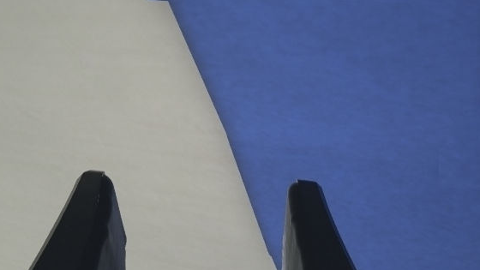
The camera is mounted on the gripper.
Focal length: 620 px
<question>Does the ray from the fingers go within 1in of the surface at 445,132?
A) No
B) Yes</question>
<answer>A</answer>
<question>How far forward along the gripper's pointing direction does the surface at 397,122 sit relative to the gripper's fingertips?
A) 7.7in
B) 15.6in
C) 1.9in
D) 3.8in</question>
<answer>C</answer>
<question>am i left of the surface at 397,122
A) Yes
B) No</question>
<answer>A</answer>
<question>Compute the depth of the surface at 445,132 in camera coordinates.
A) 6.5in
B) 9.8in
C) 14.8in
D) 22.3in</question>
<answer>A</answer>
